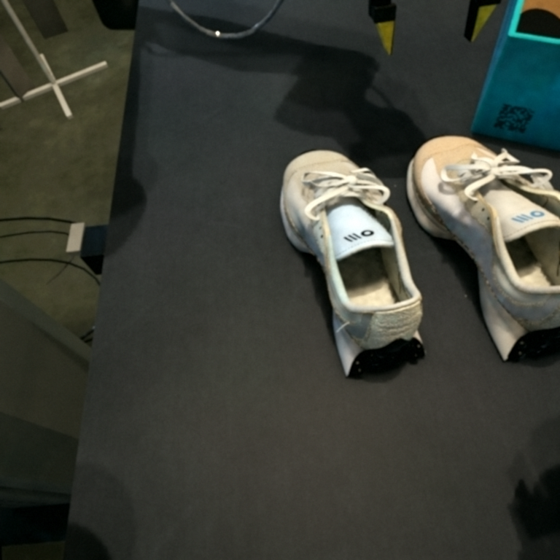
- Looking at this photo, is the surface at 412,275 or the surface at 467,44 farther from where the picture was taken?
= surface at 467,44
- Looking at this photo, what's the depth of the surface at 534,469? Report lengths in millimeters. Just the number.
= 414
- What distance is the surface at 194,397 from the camera at? Report lengths in millimeters. Just the number.
= 471
- At what distance from the camera does the surface at 187,315 appear? Report lengths in millimeters. Just the number.
= 518
- nearer the camera? the surface at 243,125 or the surface at 397,428
= surface at 397,428
